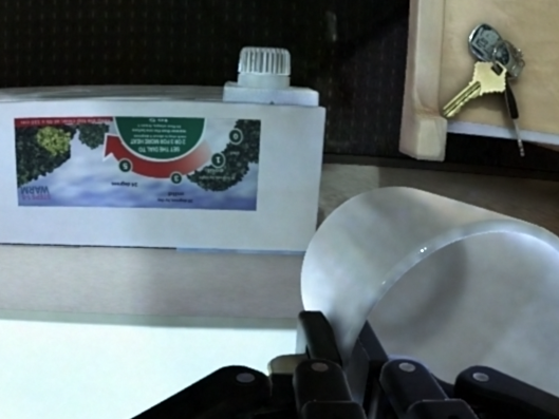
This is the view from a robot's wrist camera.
nearer of the keys at column 483, row 74 and the surface at column 314, row 56: The keys at column 483, row 74
camera-to-surface at column 113, row 374 distance: 28.9 cm
depth of the surface at column 434, row 67: 34.6 cm
the surface at column 68, row 268 or the surface at column 236, row 357 farther away: The surface at column 68, row 268
the surface at column 262, row 221 depth: 45.1 cm
